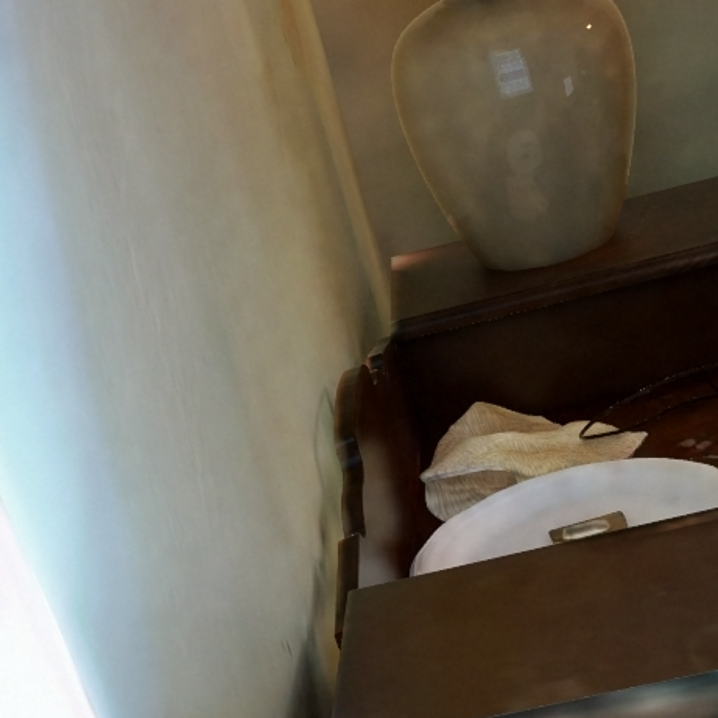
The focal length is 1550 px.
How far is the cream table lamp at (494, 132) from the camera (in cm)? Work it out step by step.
Physical size: about 21.2 cm
Edge pixels: (403, 132), (633, 132)
Apparent size = 633 - 403 = 230 px
Depth = focal length * physical size / apparent size = 1550 * 21.2 / 230 = 142.9 cm
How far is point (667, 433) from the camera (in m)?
1.362
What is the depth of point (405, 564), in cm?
121.1
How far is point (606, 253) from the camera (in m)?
1.454
